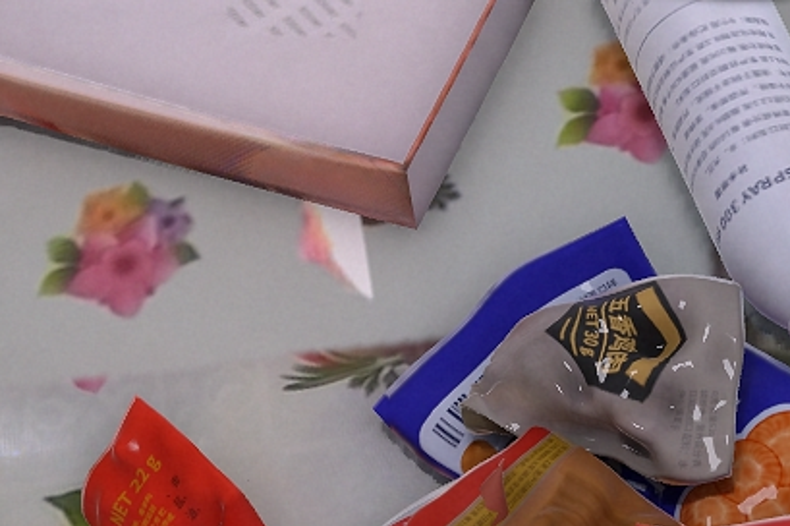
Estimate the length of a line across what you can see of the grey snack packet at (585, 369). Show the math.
True span ≈ 8.0 cm
Edges: (491, 360), (739, 385)
Apparent span = √((739 - 491)² + (385 - 360)²) = 249 px
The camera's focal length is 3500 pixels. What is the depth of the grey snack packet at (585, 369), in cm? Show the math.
Depth = focal length × true span / apparent span = 3500 × 8.0 / 249 = 112.4 cm
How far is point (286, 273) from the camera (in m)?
1.180
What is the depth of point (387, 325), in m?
1.165
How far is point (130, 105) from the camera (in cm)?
118.5
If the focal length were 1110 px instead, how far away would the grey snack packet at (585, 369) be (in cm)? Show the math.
Depth = focal length × true span / apparent span = 1110 × 8.0 / 249 = 35.7 cm
